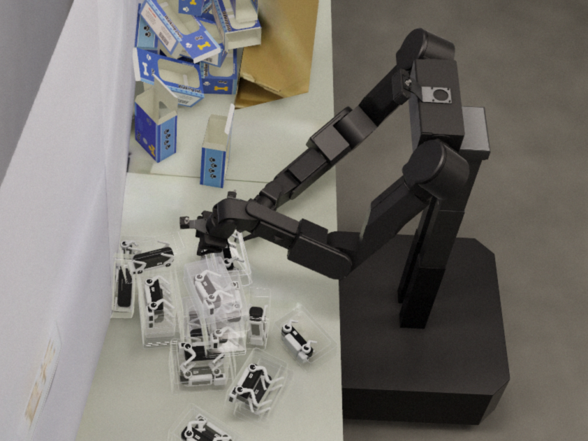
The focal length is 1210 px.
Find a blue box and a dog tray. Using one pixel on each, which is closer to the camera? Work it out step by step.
Blue box: pixel (151, 135), depth ≈ 357.4 cm
Dog tray: pixel (300, 355), depth ≈ 322.5 cm
Comparison: 322.5 < 357.4
Closer to the camera: dog tray
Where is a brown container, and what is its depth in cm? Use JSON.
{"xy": [288, 33], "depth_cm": 386.1}
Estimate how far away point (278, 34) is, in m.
3.834
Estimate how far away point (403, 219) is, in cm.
309.3
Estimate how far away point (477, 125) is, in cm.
322.8
